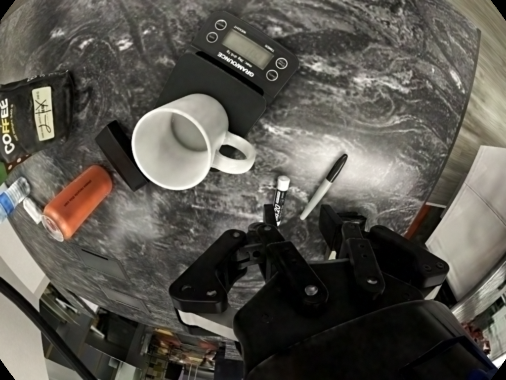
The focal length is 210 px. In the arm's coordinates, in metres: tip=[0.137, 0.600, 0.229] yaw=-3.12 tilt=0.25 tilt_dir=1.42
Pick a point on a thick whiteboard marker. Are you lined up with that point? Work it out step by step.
Thick whiteboard marker: at (282, 182)
Going straight down, the gripper lands at: (283, 146)
Error right in the image ~ 0.000 m
Error up in the image ~ -0.052 m
Image right, in the arm's axes = (cos(yaw), sin(yaw)) = (cos(-3.12), sin(-3.12)) = (-1.000, -0.022)
Image up, in the arm's axes = (-sin(yaw), cos(yaw)) = (0.022, -1.000)
Move = error right * image right + error up * image up = 0.000 * (-1.000, -0.022) + (-0.052) * (0.022, -1.000) = (-0.001, 0.052) m
New position = tip + move = (0.137, 0.600) + (-0.001, 0.052) = (0.136, 0.652) m
Length of the move = sqrt((-0.001)**2 + 0.052**2) = 0.052 m
Lined up (within 0.02 m)? 0.052 >= 0.02, so no
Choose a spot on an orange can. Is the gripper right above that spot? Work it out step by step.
Orange can: at (63, 210)
Going straight down, the gripper lands at: (283, 146)
Error right in the image ~ -0.324 m
Error up in the image ~ -0.037 m
Image right, in the arm's axes = (cos(yaw), sin(yaw)) = (cos(-3.12), sin(-3.12)) = (-1.000, -0.022)
Image up, in the arm's axes = (-sin(yaw), cos(yaw)) = (0.022, -1.000)
Move = error right * image right + error up * image up = -0.324 * (-1.000, -0.022) + (-0.037) * (0.022, -1.000) = (0.323, 0.044) m
New position = tip + move = (0.137, 0.600) + (0.323, 0.044) = (0.460, 0.644) m
Length of the move = sqrt(0.323**2 + 0.044**2) = 0.326 m
Lined up (within 0.02 m)? 0.326 >= 0.02, so no
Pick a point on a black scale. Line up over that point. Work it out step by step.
Black scale: at (237, 51)
Going straight down, the gripper lands at: (283, 146)
Error right in the image ~ -0.062 m
Error up in the image ~ 0.132 m
Image right, in the arm's axes = (cos(yaw), sin(yaw)) = (cos(-3.12), sin(-3.12)) = (-1.000, -0.022)
Image up, in the arm's axes = (-sin(yaw), cos(yaw)) = (0.022, -1.000)
Move = error right * image right + error up * image up = -0.062 * (-1.000, -0.022) + 0.132 * (0.022, -1.000) = (0.065, -0.131) m
New position = tip + move = (0.137, 0.600) + (0.065, -0.131) = (0.202, 0.469) m
Length of the move = sqrt(0.065**2 + (-0.131)**2) = 0.146 m
Lined up already (within 0.02 m)? 0.146 >= 0.02, so no
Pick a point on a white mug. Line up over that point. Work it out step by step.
White mug: at (175, 151)
Going straight down, the gripper lands at: (283, 146)
Error right in the image ~ -0.139 m
Error up in the image ~ 0.016 m, after correcting for the viewing angle (in raw pixels, the point is below the landing spot)
Image right, in the arm's axes = (cos(yaw), sin(yaw)) = (cos(-3.12), sin(-3.12)) = (-1.000, -0.022)
Image up, in the arm's axes = (-sin(yaw), cos(yaw)) = (0.022, -1.000)
Move = error right * image right + error up * image up = -0.139 * (-1.000, -0.022) + 0.016 * (0.022, -1.000) = (0.139, -0.013) m
New position = tip + move = (0.137, 0.600) + (0.139, -0.013) = (0.276, 0.587) m
Length of the move = sqrt(0.139**2 + (-0.013)**2) = 0.140 m
Lined up already (within 0.02 m)? 0.140 >= 0.02, so no
